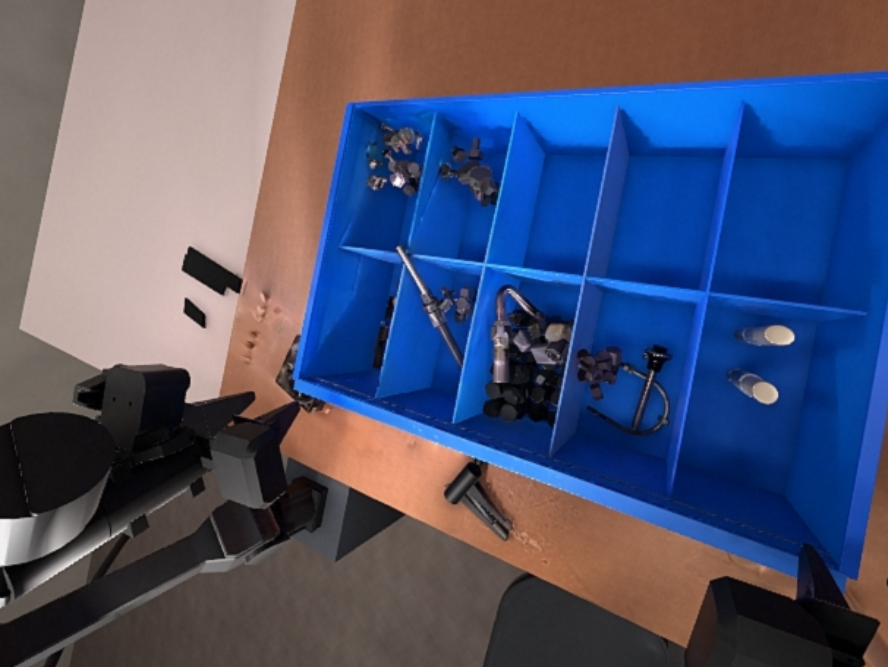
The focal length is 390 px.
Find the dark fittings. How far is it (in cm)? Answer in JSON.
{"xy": [604, 368], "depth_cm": 39.4}
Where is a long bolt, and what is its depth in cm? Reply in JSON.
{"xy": [655, 352], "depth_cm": 41.8}
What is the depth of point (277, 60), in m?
0.77
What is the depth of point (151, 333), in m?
0.86
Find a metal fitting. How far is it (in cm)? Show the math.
Location: (554, 339)
Edges: (538, 363), (545, 321)
Size in pixels = √((545 − 538)² + (363 − 321)²) = 43 px
True size ≈ 4.7 cm
Distance = focal length × true size / size in pixels = 390 × 4.7 / 43 = 42.6 cm
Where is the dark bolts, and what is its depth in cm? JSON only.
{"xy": [474, 176], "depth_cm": 43.5}
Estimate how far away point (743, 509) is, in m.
0.33
